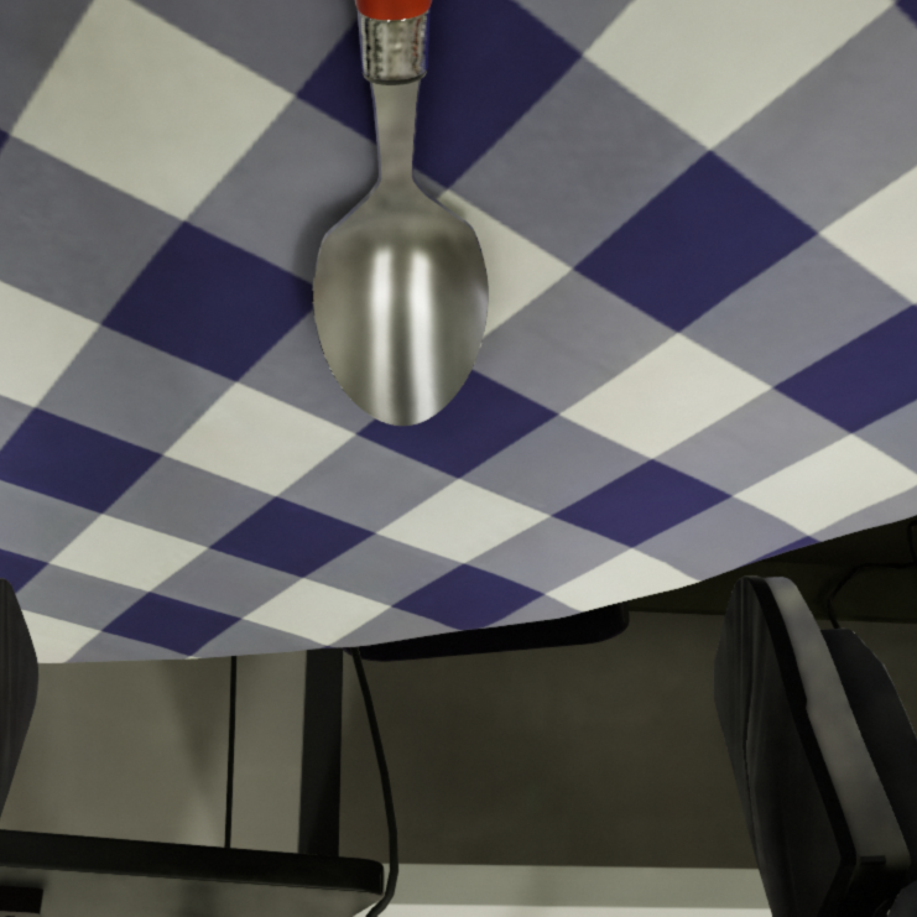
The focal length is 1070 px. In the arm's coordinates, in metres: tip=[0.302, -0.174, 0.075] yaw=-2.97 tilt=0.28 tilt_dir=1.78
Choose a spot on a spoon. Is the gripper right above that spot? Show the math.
Spoon: at (406, 287)
Where the gripper would land: (372, 52)
Error right in the image: about 0.007 m
Error up in the image: about -0.069 m
Image right, in the arm's axes = (cos(yaw), sin(yaw)) = (cos(-2.97), sin(-2.97)) = (-0.985, -0.171)
Image up, in the arm's axes = (-sin(yaw), cos(yaw)) = (0.171, -0.985)
Move = error right * image right + error up * image up = 0.007 * (-0.985, -0.171) + (-0.069) * (0.171, -0.985) = (-0.019, 0.067) m
New position = tip + move = (0.302, -0.174) + (-0.019, 0.067) = (0.283, -0.107) m
Distance to move = sqrt((-0.019)^2 + 0.067^2) = 0.070 m
Lined up (within 0.02 m)? 0.070 >= 0.02, so no
